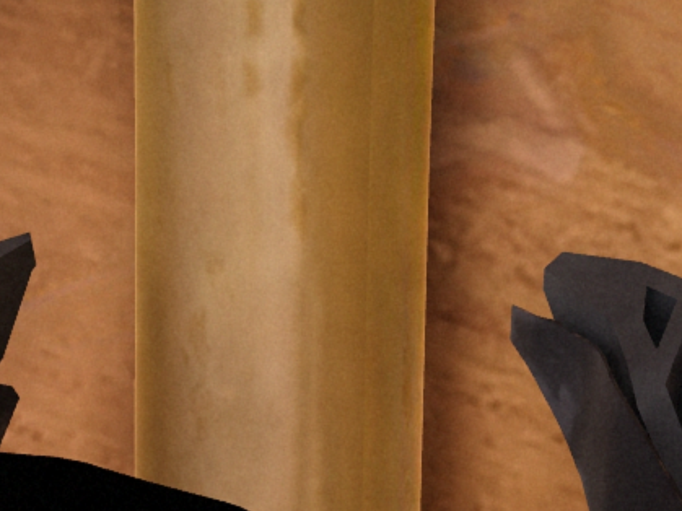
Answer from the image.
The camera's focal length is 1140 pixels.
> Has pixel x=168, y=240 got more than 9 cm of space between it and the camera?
Yes
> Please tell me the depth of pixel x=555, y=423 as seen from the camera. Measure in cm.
Roughly 20.2 cm
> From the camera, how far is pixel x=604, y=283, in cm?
Roughly 13.3 cm
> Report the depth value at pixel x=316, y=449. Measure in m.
Roughly 0.153 m
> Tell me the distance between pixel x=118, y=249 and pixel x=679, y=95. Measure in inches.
Roughly 4.0 in
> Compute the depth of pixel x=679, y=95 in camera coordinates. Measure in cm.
Roughly 19.5 cm
